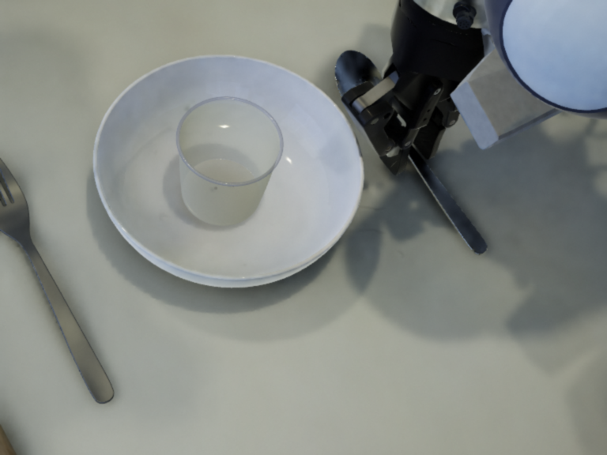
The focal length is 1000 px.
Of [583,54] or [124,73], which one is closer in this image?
[583,54]

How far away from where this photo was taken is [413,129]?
0.674 m

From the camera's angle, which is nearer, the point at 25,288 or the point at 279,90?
the point at 25,288

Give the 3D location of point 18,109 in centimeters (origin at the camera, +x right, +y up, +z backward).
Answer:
(-20.7, 8.6, -72.4)

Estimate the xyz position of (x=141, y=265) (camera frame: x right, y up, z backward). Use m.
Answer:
(-0.110, -0.025, -0.676)

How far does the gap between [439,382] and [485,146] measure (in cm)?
18.9

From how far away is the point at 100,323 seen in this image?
2.137 ft

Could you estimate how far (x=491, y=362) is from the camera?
678mm

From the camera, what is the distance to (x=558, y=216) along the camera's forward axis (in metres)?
0.746

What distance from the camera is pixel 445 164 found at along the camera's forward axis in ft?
2.476

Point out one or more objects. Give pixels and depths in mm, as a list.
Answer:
- fork (78, 347): 636 mm
- translucent cup (224, 132): 691 mm
- spoon (473, 244): 719 mm

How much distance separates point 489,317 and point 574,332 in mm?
62

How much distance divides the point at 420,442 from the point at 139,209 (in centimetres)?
24.3

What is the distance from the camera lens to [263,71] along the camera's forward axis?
71.3 cm

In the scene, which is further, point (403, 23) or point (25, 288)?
point (25, 288)

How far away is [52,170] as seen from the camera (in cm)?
70.3

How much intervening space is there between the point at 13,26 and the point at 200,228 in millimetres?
227

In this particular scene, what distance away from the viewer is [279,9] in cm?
80.8
